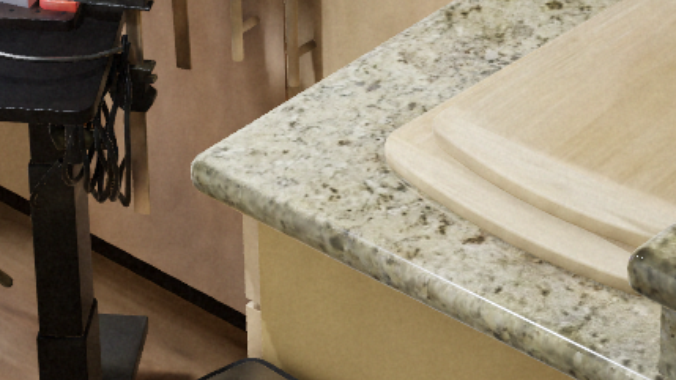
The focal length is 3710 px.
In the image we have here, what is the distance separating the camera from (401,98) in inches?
126.98

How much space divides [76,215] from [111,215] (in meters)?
0.525

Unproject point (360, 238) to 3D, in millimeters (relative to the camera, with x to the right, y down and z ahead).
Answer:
(18, 40, 3053)

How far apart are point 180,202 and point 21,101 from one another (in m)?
0.794

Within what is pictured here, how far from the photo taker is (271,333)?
3244 mm

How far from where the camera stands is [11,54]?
346.3 centimetres

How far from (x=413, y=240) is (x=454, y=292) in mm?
74

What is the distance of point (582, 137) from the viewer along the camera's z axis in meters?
3.105

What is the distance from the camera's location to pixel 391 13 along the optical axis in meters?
3.831

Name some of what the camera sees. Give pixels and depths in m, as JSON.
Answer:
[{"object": "drawer", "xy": [254, 287], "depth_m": 3.233}]

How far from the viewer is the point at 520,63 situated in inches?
126.12

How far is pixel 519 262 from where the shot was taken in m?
3.017

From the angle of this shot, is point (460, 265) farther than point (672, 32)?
No

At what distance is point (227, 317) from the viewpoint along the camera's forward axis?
4.293 metres

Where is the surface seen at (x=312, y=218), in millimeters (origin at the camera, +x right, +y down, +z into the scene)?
(-21, 24, 3081)

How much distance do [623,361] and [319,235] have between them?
12.23 inches

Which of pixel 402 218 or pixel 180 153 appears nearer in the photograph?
pixel 402 218
